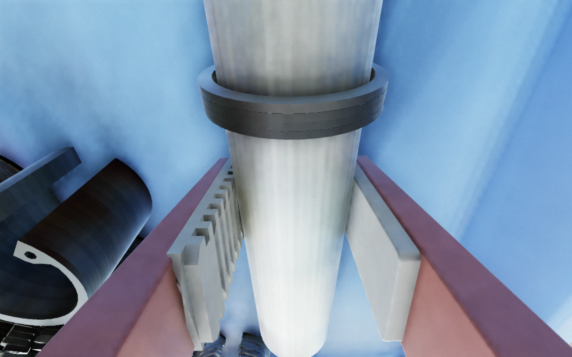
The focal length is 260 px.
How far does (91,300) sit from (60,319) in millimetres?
57

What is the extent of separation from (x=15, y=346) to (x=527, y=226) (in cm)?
14.5

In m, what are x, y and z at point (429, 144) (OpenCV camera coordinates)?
(0.042, -0.010, 0.077)

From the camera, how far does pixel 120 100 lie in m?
0.071

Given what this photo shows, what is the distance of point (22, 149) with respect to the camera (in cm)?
7.9

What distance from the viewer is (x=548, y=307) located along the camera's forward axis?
7.0 cm

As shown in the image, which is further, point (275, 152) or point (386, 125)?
point (386, 125)

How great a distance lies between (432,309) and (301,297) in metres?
0.045

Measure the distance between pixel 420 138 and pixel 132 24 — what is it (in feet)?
0.264

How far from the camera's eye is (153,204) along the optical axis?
90mm

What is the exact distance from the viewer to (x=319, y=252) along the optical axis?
0.206 feet

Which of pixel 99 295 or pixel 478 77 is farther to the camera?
pixel 478 77

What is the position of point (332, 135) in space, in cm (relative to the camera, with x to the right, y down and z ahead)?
(0.7, -0.7, 4.0)

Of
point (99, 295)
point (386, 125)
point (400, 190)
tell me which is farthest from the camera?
point (386, 125)

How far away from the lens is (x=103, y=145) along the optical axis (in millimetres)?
78

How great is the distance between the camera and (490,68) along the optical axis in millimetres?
66

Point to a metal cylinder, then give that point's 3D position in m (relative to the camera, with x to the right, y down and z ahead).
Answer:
(277, 59), at (-0.001, -0.016, 0.036)

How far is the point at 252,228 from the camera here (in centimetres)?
6.1
